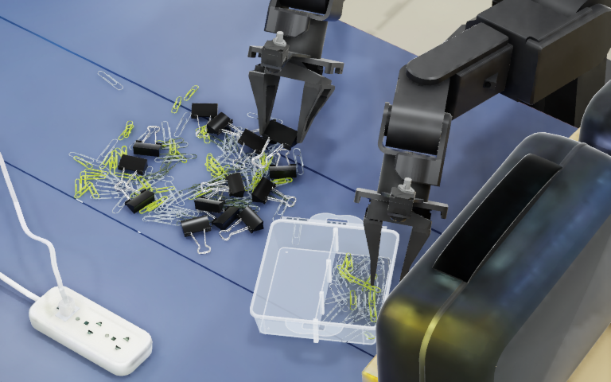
The clear plastic divided box at (309, 247) appears at a camera distance of 2.7 m.
The segment joining the black binder clip at (278, 133) and the white power strip at (114, 348) has a length of 0.3 m.
Measured from the camera, the spot at (57, 25) is 3.0 m away.
The scene depth at the white plug at (68, 309) is 2.6 m.
The z-distance from the camera to the white power strip at (114, 348) is 2.6 m.
